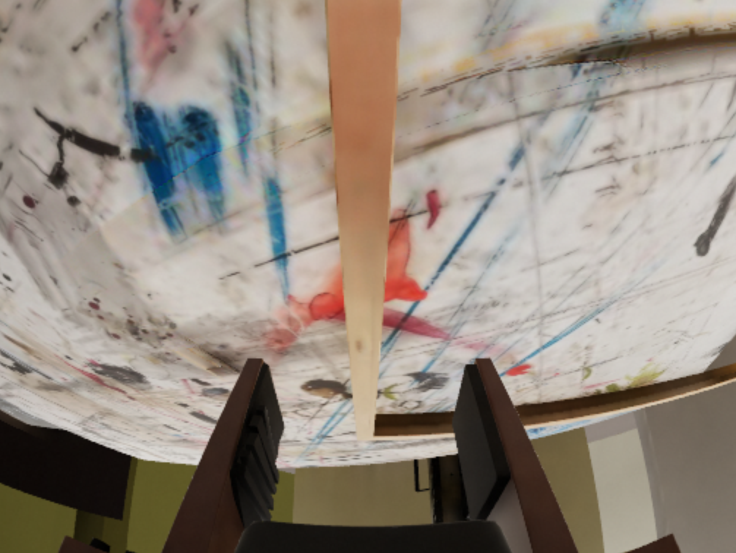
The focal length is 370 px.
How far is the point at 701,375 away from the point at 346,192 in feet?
1.296

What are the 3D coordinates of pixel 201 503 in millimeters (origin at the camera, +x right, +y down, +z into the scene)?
(-31, 43, 56)

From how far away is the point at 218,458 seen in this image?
66 mm

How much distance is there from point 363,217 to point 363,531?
0.065 meters

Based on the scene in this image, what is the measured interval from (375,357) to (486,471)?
0.232ft

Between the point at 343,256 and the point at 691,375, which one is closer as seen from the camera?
the point at 343,256

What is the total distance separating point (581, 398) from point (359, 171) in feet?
0.908

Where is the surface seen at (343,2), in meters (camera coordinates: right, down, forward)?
(-0.004, -0.041, 0.045)

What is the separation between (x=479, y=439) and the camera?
7.8 centimetres

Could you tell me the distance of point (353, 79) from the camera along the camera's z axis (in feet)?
0.184

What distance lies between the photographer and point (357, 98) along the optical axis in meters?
0.059

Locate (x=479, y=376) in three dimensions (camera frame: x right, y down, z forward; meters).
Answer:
(0.028, 0.025, 0.089)

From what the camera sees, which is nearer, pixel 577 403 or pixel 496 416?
pixel 496 416

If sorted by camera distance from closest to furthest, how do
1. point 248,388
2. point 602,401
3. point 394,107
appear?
1. point 394,107
2. point 248,388
3. point 602,401

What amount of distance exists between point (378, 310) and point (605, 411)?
0.801 feet

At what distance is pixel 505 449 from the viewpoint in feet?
0.225

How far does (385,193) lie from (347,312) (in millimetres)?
46

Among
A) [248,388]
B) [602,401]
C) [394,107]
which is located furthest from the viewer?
[602,401]

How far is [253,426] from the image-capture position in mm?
74

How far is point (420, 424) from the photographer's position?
0.246m

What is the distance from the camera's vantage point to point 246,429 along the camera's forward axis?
0.246 feet

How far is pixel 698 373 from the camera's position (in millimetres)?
254

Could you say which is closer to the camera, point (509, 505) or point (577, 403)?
point (509, 505)
